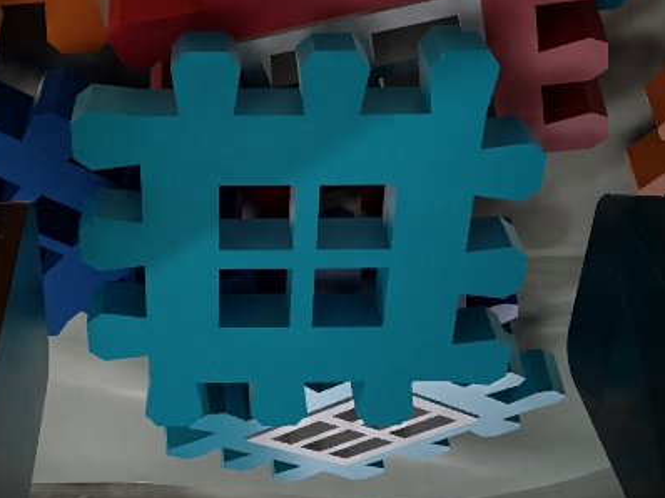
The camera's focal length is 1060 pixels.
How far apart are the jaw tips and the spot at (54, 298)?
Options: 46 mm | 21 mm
46 mm
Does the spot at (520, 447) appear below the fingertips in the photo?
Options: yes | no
yes
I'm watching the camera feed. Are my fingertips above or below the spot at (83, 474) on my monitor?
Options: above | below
above
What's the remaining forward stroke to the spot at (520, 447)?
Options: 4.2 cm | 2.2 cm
4.2 cm
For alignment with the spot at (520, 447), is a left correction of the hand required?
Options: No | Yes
No
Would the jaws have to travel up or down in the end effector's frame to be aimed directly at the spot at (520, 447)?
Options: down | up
down
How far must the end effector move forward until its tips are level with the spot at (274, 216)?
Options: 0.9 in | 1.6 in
0.9 in
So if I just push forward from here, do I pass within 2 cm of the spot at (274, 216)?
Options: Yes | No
Yes
